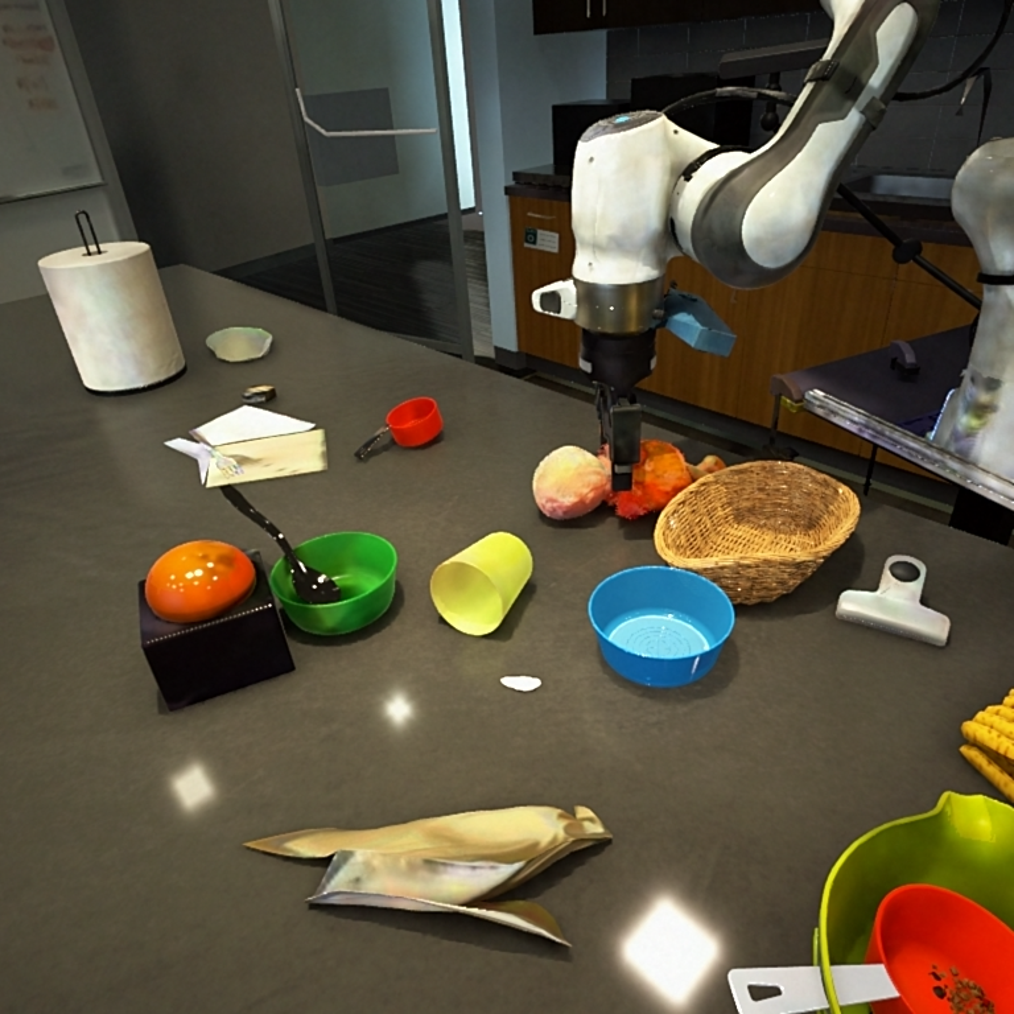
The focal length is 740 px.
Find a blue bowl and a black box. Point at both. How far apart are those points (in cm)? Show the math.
Blue bowl: at (672, 637), depth: about 65.5 cm
Black box: at (201, 637), depth: about 59.8 cm
Offset across the image: about 39.3 cm
Depth offset = 65.5 - 59.8 = 5.7 cm
Total distance = sqrt(offset across the image^2 + depth offset^2) = sqrt(39.3^2 + 5.7^2) = 39.7 cm
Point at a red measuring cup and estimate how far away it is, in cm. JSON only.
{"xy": [914, 923], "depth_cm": 38.9}
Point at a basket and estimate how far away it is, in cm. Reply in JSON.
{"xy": [810, 483], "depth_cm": 78.7}
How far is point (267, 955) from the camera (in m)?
0.45
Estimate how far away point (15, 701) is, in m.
0.64
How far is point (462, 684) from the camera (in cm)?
62.6
